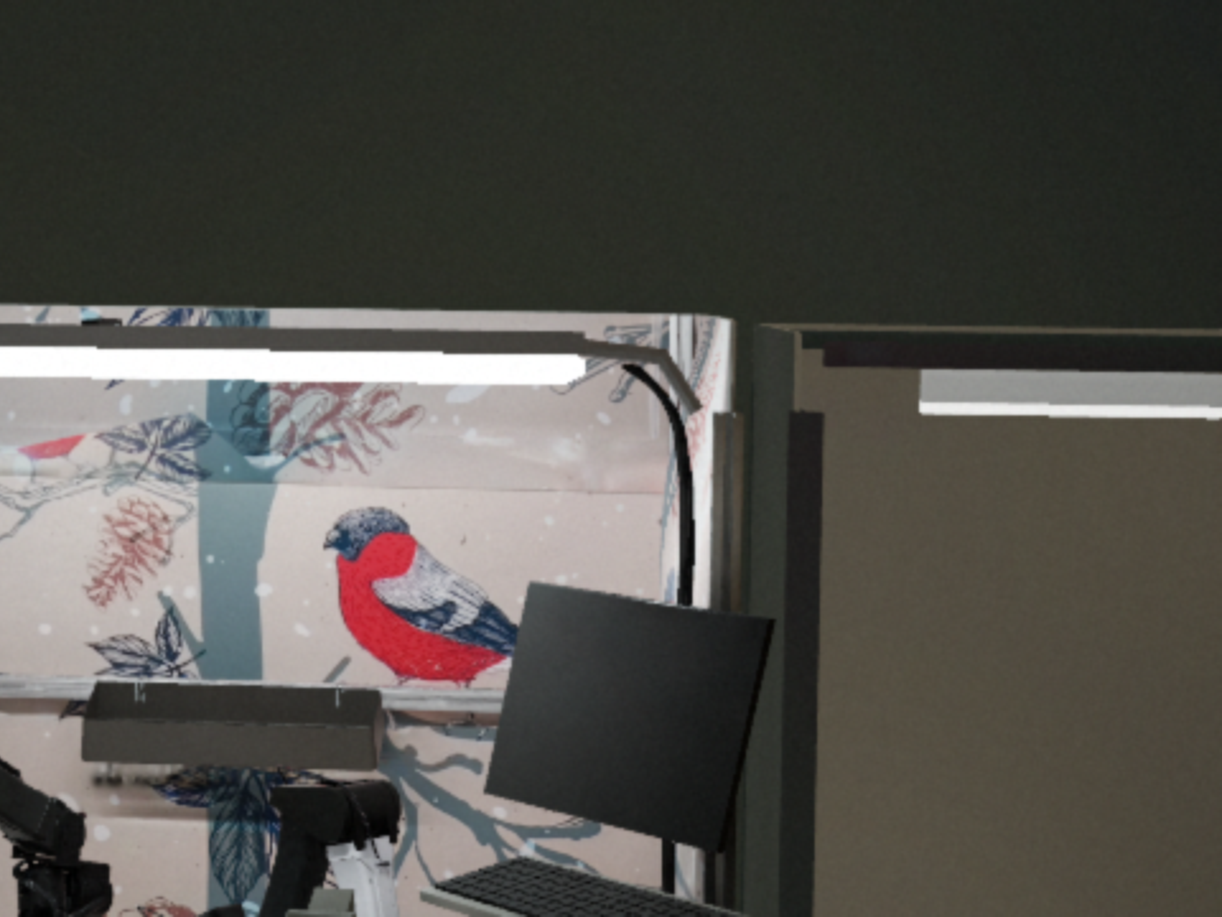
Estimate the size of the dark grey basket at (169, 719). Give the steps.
Real size: about 40.7 cm
Opposite edges: (82, 719), (384, 727)
Apparent size = sqrt((384 - 82)^2 + (727 - 719)^2) = 302 px
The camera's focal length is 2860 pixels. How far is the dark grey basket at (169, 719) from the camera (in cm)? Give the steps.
Depth = focal length * real size / apparent size = 2860 * 40.7 / 302 = 385.4 cm
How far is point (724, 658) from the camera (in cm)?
270.4
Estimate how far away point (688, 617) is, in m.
2.750
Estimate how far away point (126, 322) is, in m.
3.985
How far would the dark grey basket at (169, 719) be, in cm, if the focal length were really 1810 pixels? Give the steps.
Depth = focal length * real size / apparent size = 1810 * 40.7 / 302 = 243.9 cm
